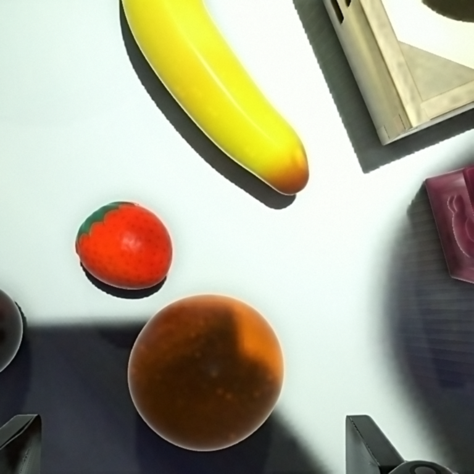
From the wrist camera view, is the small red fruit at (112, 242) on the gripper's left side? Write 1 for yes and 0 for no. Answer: 1
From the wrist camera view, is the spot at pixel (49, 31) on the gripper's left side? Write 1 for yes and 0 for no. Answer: 1
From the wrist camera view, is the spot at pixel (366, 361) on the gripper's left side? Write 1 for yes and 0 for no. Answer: 0
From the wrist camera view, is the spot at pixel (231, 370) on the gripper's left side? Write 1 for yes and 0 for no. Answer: 0
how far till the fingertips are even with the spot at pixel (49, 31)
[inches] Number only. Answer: 4.6
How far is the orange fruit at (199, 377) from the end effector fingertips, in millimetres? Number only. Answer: 50
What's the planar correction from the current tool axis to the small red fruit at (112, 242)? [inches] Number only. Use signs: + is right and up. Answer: [-1.7, 2.2]
